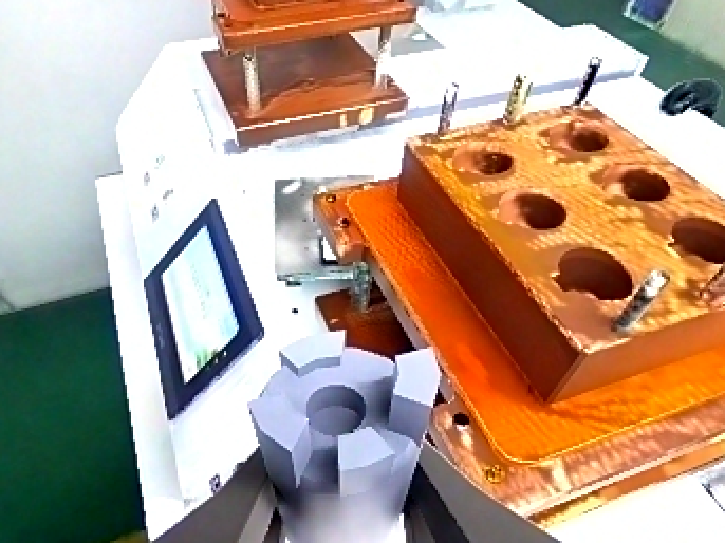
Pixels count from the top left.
the touch screen at pixel (212, 334) left/right from fingers: left: 111 mm
